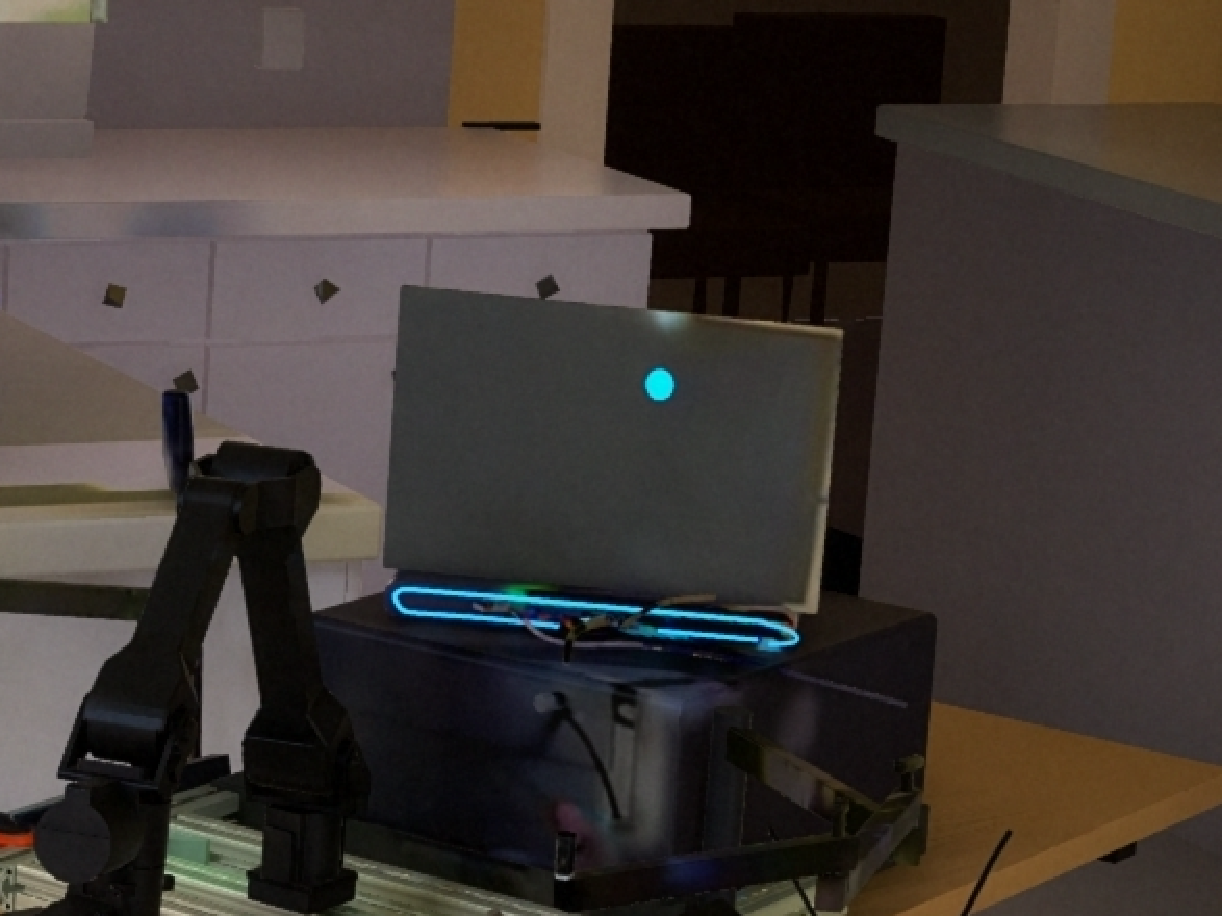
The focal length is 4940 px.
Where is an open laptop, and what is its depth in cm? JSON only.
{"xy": [646, 506], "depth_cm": 398.4}
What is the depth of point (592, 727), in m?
3.862
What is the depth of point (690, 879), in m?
3.274
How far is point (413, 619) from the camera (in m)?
4.013
